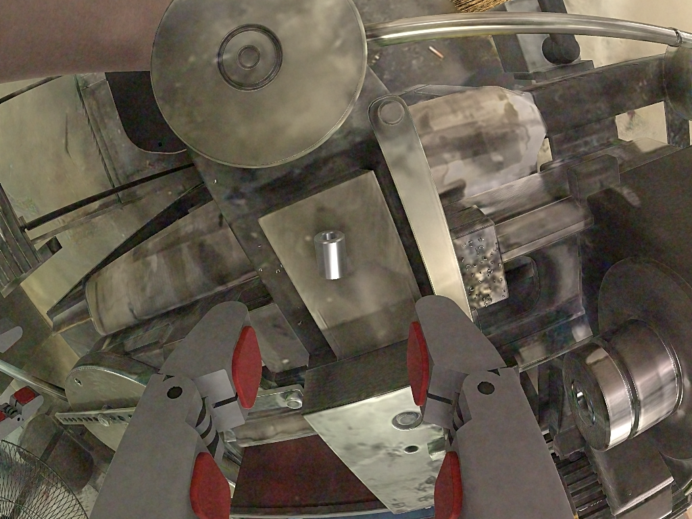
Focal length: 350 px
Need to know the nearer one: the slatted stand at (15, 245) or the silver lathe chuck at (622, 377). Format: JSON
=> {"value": "silver lathe chuck"}
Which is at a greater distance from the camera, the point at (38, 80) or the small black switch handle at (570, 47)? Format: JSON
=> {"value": "point at (38, 80)"}
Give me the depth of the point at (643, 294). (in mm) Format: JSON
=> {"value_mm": 153}
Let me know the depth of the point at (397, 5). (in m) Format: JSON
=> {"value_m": 0.784}
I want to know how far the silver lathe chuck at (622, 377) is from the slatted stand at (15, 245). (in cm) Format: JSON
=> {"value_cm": 70.9}
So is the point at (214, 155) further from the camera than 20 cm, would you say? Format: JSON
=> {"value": false}
